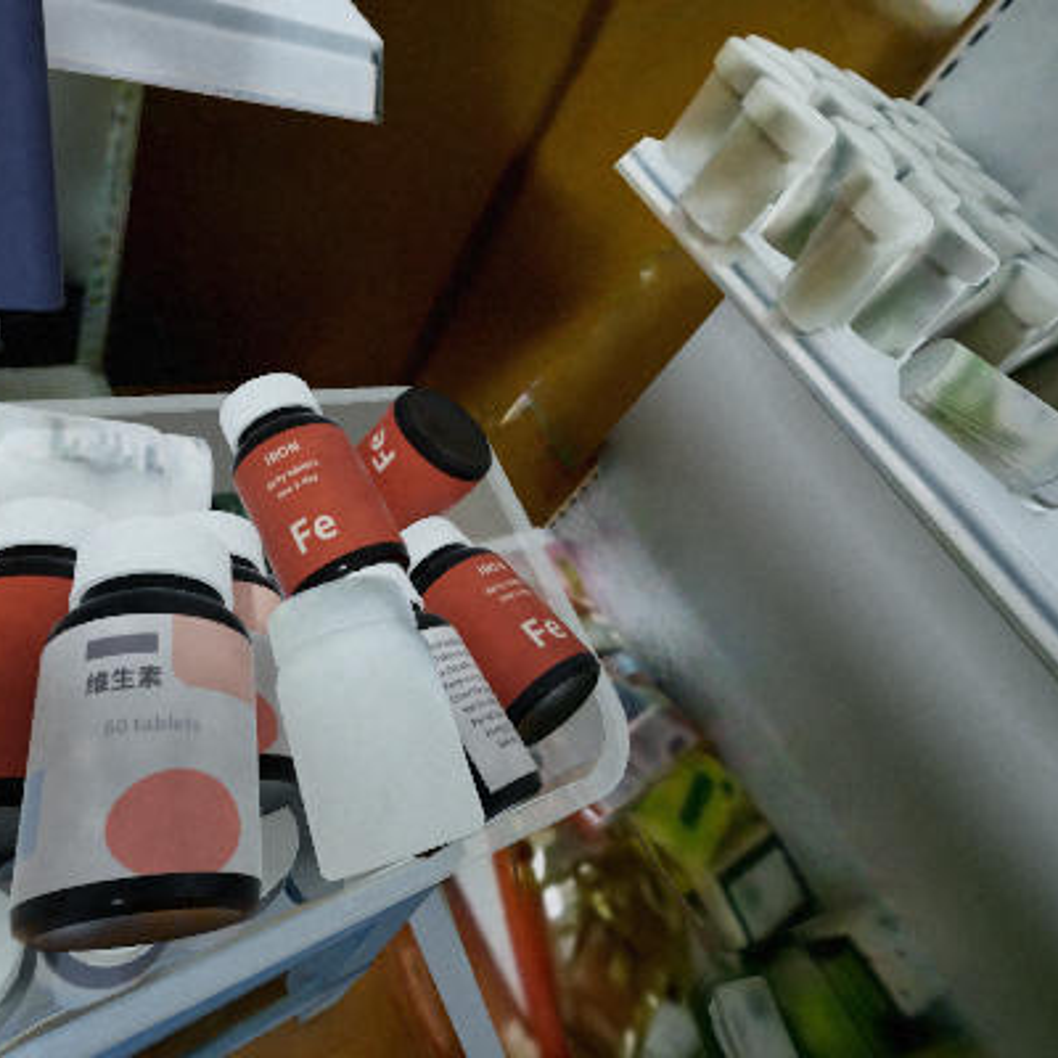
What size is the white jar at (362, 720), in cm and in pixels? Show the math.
Physical size ≈ 8.7 cm
Edge pixels: (319, 584), (406, 856)
Size in pixels = √((406 − 319)² + (856 − 584)²) = 286 px
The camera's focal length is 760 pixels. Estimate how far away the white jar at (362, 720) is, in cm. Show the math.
Depth = focal length × physical size / size in pixels = 760 × 8.7 / 286 = 23.1 cm
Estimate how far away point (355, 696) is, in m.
0.233
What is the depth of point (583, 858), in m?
0.720
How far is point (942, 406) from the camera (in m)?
0.385
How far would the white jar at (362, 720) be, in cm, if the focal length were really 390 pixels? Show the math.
Depth = focal length × physical size / size in pixels = 390 × 8.7 / 286 = 11.9 cm
